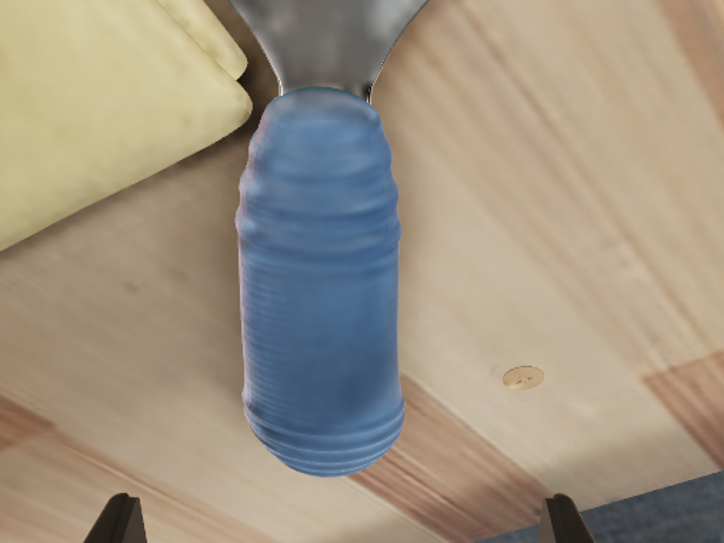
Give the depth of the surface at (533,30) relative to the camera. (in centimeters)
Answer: 9.9 centimeters
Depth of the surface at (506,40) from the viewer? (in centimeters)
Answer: 10.0 centimeters
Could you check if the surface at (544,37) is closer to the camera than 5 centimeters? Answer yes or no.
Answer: no
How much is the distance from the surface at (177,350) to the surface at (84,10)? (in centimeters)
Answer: 7.0 centimeters
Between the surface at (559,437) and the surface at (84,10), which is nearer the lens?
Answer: the surface at (84,10)
